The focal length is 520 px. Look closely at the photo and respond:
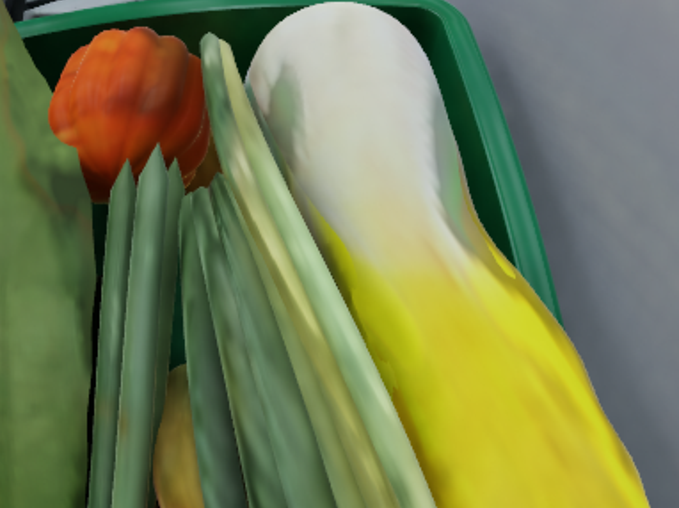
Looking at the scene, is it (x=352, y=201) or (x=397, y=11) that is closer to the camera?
(x=352, y=201)

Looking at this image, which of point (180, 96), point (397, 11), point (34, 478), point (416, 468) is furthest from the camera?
point (397, 11)

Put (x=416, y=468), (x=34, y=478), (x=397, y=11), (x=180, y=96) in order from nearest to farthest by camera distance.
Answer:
1. (x=416, y=468)
2. (x=34, y=478)
3. (x=180, y=96)
4. (x=397, y=11)

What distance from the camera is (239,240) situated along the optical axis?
106 millimetres

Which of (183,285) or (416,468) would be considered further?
(183,285)

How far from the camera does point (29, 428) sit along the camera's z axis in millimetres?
112

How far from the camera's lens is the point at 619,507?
0.08m

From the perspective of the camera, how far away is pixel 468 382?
9.8 cm

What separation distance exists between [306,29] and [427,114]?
0.155 ft

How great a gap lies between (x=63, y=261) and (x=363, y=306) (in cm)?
8.1

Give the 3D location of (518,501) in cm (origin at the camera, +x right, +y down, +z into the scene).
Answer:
(3.1, 4.2, 7.9)

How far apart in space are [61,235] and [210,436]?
0.07 m

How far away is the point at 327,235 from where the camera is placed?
131 mm

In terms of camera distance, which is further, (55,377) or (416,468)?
(55,377)

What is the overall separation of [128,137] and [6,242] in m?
0.05

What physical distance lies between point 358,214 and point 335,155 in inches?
0.67

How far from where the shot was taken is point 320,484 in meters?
0.08

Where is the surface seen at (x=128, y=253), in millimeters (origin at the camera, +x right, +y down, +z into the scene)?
(-53, -1, 125)

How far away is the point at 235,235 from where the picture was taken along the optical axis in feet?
0.35

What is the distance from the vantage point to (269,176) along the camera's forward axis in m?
0.12

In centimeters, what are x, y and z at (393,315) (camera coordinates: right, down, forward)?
(1.2, 1.3, 11.2)

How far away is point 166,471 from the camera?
10.7 centimetres

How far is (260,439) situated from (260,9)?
153mm
